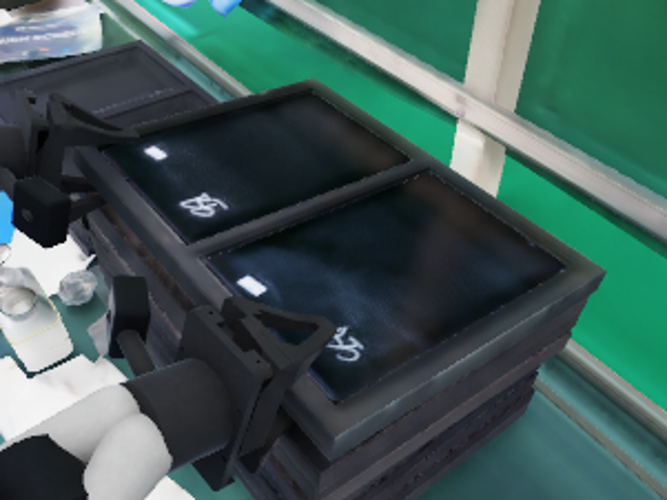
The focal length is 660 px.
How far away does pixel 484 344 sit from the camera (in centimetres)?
47.7

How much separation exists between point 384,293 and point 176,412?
0.216 m

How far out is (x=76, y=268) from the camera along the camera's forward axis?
857 millimetres

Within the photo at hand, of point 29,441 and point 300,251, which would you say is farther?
point 300,251

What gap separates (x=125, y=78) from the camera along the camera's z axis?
44.18 inches

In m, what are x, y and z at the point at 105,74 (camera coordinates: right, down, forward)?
(-0.393, -0.303, 1.130)

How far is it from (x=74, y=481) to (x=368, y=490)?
29.6 cm

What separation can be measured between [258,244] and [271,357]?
189mm

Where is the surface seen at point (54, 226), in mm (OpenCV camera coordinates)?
(-211, -18, 489)

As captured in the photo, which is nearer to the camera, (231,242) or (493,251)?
(231,242)

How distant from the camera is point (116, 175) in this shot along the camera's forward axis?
587mm

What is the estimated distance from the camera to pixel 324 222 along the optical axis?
1.886 feet

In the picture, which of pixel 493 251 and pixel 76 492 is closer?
pixel 76 492

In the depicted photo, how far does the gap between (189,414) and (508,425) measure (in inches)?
18.29

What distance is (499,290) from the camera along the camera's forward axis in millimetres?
531

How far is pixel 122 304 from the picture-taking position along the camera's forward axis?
16.04 inches

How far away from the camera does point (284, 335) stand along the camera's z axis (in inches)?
18.37
